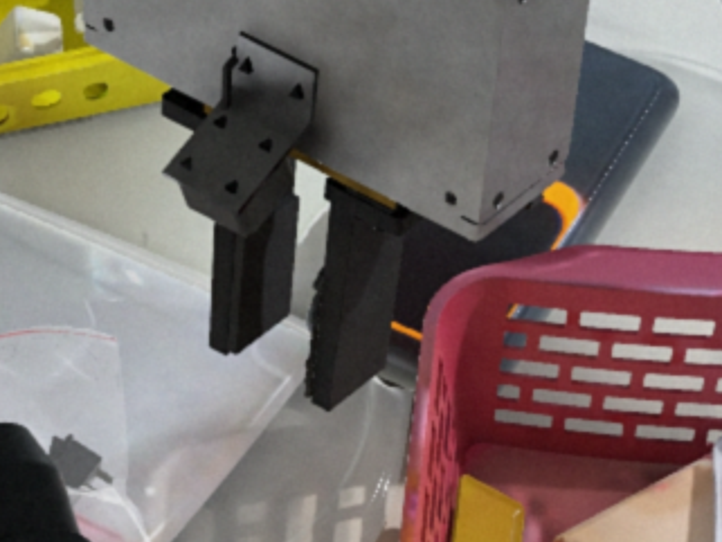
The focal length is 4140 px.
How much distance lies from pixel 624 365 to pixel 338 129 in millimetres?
196

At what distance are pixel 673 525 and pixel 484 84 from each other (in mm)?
257

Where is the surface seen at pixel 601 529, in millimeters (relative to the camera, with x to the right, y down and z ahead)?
(76, 82, 1317)

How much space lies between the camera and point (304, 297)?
1.383 m

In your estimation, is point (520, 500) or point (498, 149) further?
point (520, 500)

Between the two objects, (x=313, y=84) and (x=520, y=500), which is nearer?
(x=313, y=84)

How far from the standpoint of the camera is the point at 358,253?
1.190 meters

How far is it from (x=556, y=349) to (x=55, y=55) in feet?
0.633

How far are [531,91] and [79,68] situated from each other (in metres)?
0.288

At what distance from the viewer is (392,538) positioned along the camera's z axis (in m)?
1.339

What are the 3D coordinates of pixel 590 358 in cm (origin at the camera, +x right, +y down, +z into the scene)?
(7.3, 2.8, 131.2)

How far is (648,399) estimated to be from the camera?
1.326 metres

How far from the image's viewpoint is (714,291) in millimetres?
1284

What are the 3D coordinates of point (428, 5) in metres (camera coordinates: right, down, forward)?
(0.018, -0.071, 1.109)

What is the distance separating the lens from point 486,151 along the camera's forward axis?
1.121m

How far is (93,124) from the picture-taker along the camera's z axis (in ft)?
4.640

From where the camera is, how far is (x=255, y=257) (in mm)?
1221

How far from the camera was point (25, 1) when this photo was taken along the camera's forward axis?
56.51 inches

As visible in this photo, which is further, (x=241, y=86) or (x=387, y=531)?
(x=387, y=531)

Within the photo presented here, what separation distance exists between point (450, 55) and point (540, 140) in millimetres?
47

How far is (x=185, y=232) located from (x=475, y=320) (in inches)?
5.38
